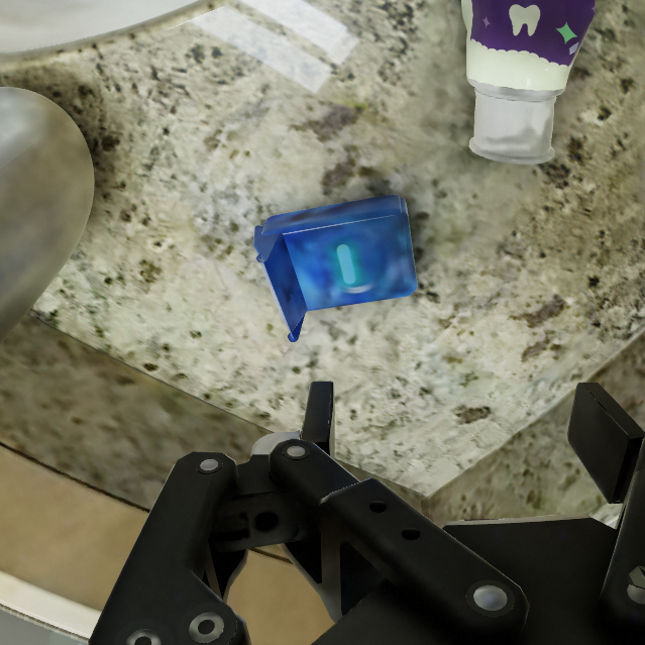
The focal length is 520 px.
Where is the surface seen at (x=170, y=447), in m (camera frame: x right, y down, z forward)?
(-0.079, 0.064, 0.258)

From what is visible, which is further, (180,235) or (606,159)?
(180,235)

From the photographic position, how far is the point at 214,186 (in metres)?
0.211

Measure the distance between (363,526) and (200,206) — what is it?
0.557 feet

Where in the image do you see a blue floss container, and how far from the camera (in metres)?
(291, 258), 0.210 metres

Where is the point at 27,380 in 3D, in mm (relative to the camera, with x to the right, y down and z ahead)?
(-148, 27, 234)

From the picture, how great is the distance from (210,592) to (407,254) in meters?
0.159

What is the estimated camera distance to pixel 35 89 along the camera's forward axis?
0.184m

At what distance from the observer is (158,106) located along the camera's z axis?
0.189 m

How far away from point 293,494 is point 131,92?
0.547 ft

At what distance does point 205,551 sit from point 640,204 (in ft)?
0.716

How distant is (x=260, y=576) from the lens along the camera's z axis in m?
0.233

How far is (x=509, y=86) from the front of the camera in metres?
0.146

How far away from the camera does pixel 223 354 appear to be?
269 millimetres

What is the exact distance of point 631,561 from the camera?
6.6cm

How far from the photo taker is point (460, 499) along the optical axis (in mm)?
310

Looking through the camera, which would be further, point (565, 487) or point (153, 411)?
point (153, 411)

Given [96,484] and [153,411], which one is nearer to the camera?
[96,484]
